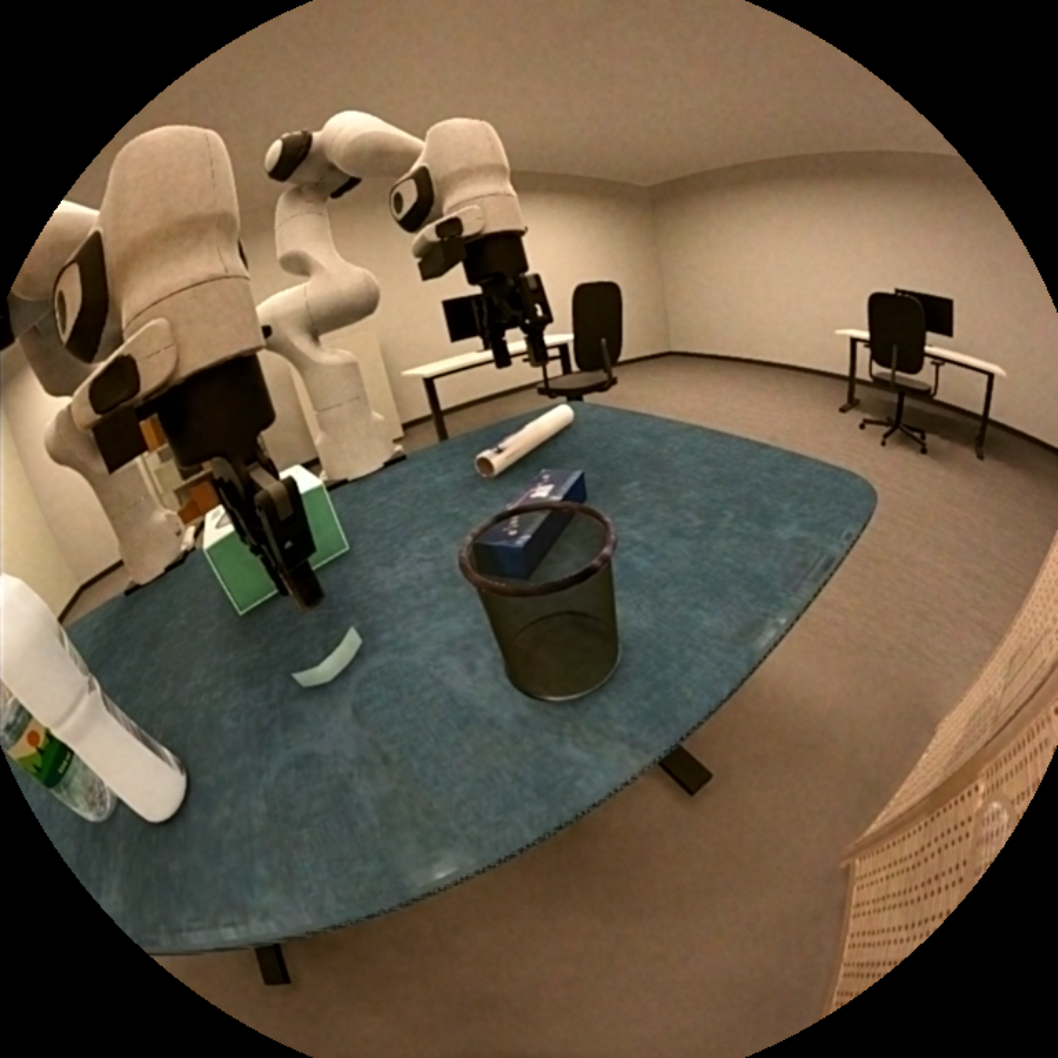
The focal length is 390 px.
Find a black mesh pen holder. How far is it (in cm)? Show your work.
Position in the image: (546, 562)
Opposite edges: (536, 502), (543, 700)
Size in pixels = √((543 - 536)² + (700 - 502)²) = 198 px
True size ≈ 12.8 cm
Depth = focal length × true size / size in pixels = 390 × 12.8 / 198 = 25.2 cm
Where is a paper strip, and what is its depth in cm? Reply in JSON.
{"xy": [336, 659], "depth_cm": 28.0}
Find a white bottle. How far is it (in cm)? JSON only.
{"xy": [159, 774], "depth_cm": 15.4}
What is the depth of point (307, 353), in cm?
56.8
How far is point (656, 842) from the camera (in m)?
0.642
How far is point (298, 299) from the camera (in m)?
0.520
